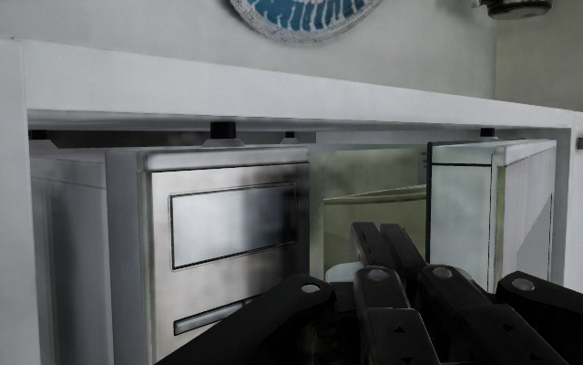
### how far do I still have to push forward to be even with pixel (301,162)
~68 mm.

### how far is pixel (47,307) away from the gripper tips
~186 mm.

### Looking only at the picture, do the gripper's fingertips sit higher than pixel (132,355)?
Yes.

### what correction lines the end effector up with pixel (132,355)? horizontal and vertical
Left by 89 mm and down by 49 mm.

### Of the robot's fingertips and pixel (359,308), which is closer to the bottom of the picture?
Pixel (359,308).

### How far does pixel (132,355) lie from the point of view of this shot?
~187 mm.

